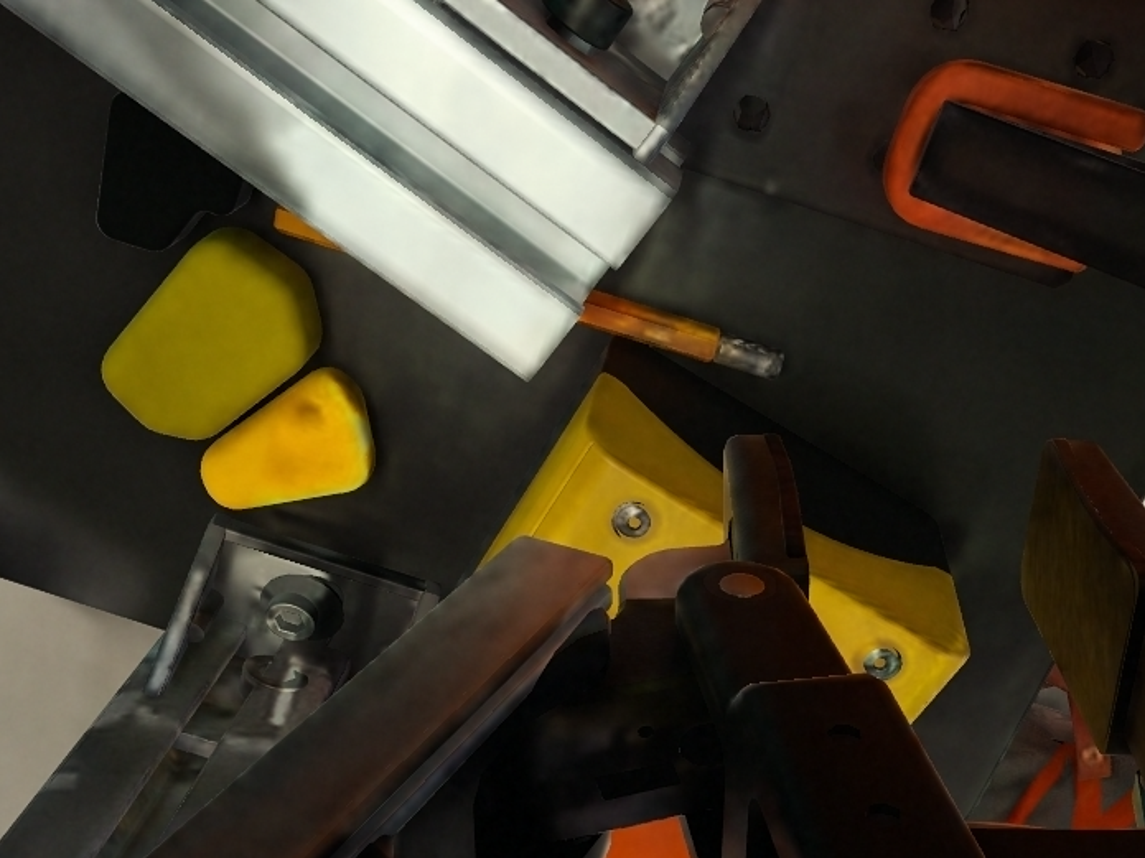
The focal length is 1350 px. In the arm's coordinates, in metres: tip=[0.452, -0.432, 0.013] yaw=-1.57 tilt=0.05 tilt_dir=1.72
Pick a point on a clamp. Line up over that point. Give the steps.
Clamp: pixel (1045, 135)
Where the gripper would land: (853, 286)
Error right in the image ≈ 0.025 m
Error up in the image ≈ 0.034 m
Image right, in the arm's axes = (cos(yaw), sin(yaw)) = (cos(-1.57), sin(-1.57)) = (0.001, -1.000)
Image up, in the arm's axes = (-sin(yaw), cos(yaw)) = (1.000, 0.001)
Move = error right × image right + error up × image up = 0.025 × (0.001, -1.000) + 0.034 × (1.000, 0.001) = (0.034, -0.025) m
New position = tip + move = (0.452, -0.432) + (0.034, -0.025) = (0.486, -0.457) m
Length of the move = √(0.034² + (-0.025)²) = 0.042 m
Lined up already (within 0.02 m)? 0.042 ≥ 0.02, so no
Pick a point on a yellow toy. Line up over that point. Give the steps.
Yellow toy: pixel (267, 452)
Where the gripper would land: (853, 286)
Error right in the image ≈ -0.114 m
Error up in the image ≈ -0.036 m
Image right, in the arm's axes = (cos(yaw), sin(yaw)) = (cos(-1.57), sin(-1.57)) = (0.001, -1.000)
Image up, in the arm's axes = (-sin(yaw), cos(yaw)) = (1.000, 0.001)
Move = error right × image right + error up × image up = -0.114 × (0.001, -1.000) + (-0.036) × (1.000, 0.001) = (-0.036, 0.114) m
New position = tip + move = (0.452, -0.432) + (-0.036, 0.114) = (0.416, -0.318) m
Length of the move = √((-0.036)² + 0.114²) = 0.120 m
Lined up already (within 0.02 m)? 0.120 ≥ 0.02, so no
